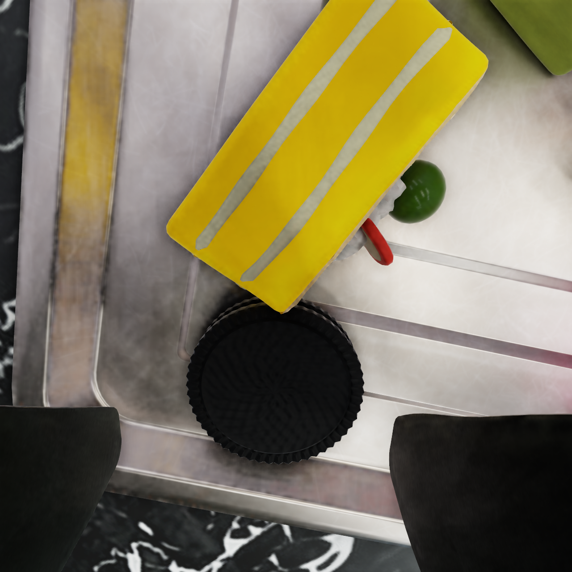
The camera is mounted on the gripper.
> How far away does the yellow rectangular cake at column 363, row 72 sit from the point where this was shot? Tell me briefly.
69 mm or so.
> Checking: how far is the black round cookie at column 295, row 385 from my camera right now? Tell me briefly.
Somewhere near 99 mm.
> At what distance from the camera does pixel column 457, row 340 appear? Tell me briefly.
About 109 mm.
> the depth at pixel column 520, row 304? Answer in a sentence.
It's roughly 106 mm from the lens.
